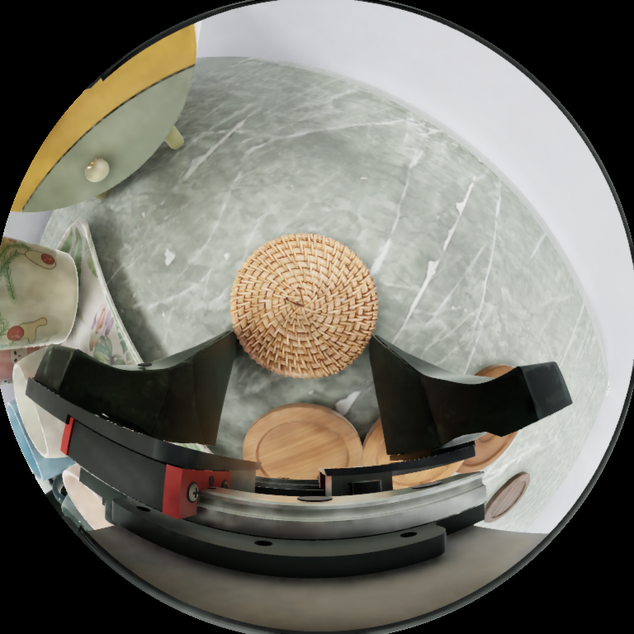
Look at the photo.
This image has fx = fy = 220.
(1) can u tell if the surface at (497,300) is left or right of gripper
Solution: right
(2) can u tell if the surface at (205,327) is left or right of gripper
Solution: left
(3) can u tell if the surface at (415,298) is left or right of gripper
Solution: right
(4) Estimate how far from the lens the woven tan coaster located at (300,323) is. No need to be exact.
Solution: 14 cm
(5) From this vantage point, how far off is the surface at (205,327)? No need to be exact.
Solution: 15 cm
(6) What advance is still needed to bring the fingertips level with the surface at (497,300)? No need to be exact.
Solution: 3 cm
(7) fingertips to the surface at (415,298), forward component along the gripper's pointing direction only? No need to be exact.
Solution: 3 cm
